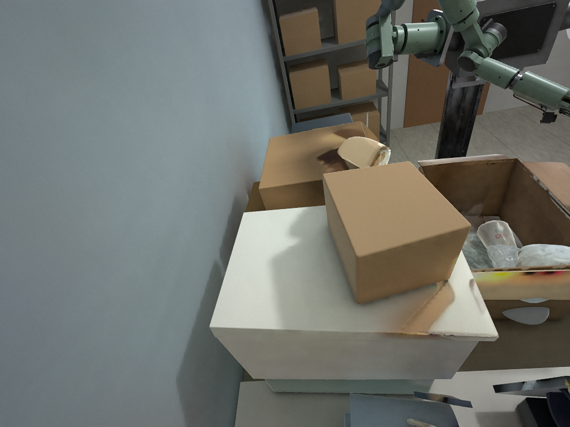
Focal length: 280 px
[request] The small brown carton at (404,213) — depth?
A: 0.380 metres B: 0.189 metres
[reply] A
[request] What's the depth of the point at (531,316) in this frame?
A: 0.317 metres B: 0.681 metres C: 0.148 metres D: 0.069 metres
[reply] B
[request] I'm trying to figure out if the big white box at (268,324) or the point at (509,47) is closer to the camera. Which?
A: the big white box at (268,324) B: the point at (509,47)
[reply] A
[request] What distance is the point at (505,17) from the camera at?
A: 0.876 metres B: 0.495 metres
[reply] A
